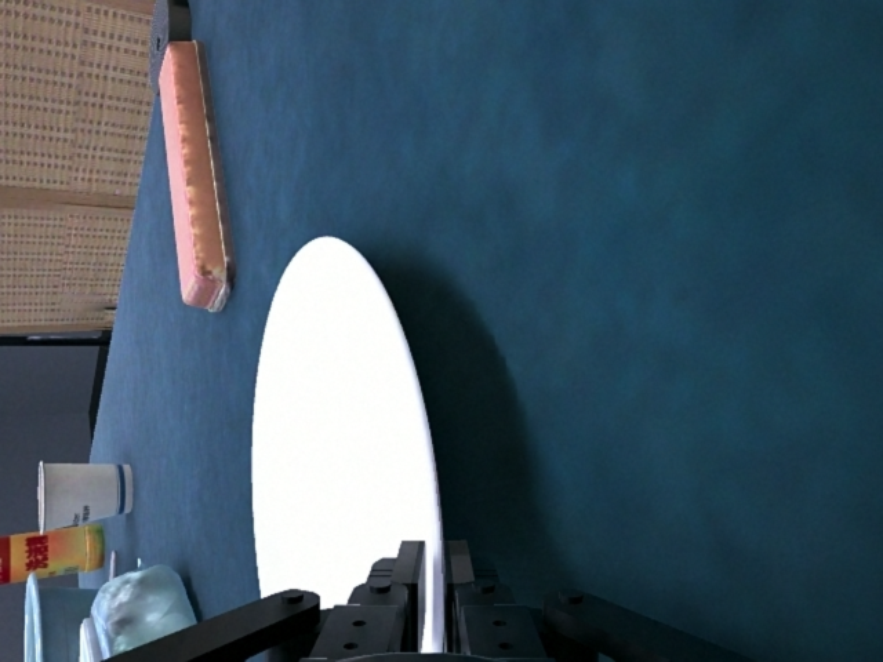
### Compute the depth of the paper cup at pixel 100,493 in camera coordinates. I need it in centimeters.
About 73.3 centimeters from the camera.

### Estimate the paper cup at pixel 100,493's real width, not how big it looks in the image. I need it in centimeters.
I'd say 6.1 centimeters.

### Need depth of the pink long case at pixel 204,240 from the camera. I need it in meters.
Its depth is about 0.441 meters.

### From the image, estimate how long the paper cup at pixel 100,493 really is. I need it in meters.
About 0.105 meters.

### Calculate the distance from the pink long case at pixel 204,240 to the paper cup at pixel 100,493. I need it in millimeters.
~424 millimeters

